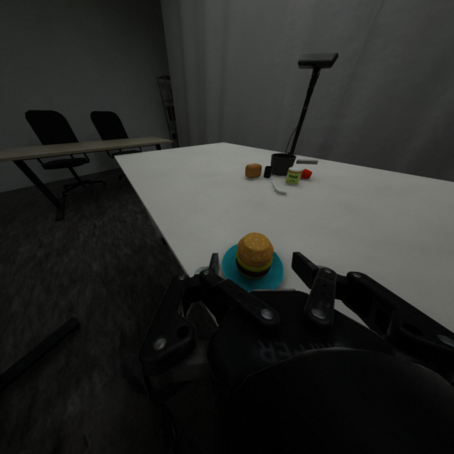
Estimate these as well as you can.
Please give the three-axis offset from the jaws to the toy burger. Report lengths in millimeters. right: 1 mm, up: 10 mm, forward: 6 mm
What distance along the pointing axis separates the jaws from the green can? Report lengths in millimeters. 343 mm
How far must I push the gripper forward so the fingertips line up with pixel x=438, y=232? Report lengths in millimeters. 116 mm
